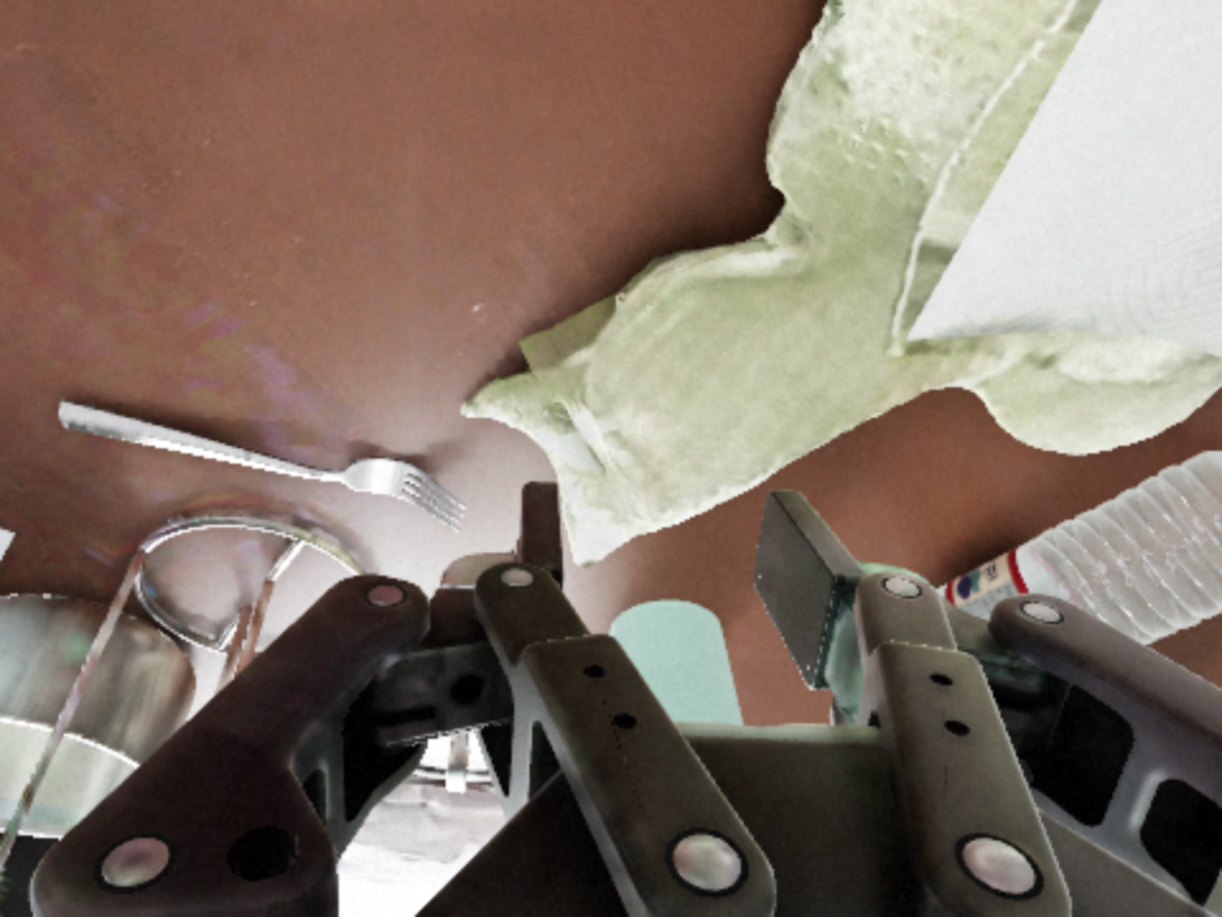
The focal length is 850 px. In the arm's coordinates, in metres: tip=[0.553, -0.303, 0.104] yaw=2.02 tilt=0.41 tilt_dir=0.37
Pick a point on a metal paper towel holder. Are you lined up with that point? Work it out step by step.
Metal paper towel holder: pixel (238, 640)
Spot straight below the gripper: (624, 145)
Gap right in the image ≈ -0.173 m
Gap up in the image ≈ -0.282 m
Image right, in the arm's axes = (cos(yaw), sin(yaw)) = (cos(2.02), sin(2.02)) = (-0.434, 0.901)
Image up, in the arm's axes = (-sin(yaw), cos(yaw)) = (-0.901, -0.434)
Move = gap right × image right + gap up × image up = -0.173 × (-0.434, 0.901) + (-0.282) × (-0.901, -0.434) = (0.329, -0.033) m
Goal = tip + move = (0.553, -0.303) + (0.329, -0.033) = (0.882, -0.336) m
Length of the move = √(0.329² + (-0.033)²) = 0.331 m
Lined up (within 0.02 m)? 0.331 ≥ 0.02, so no
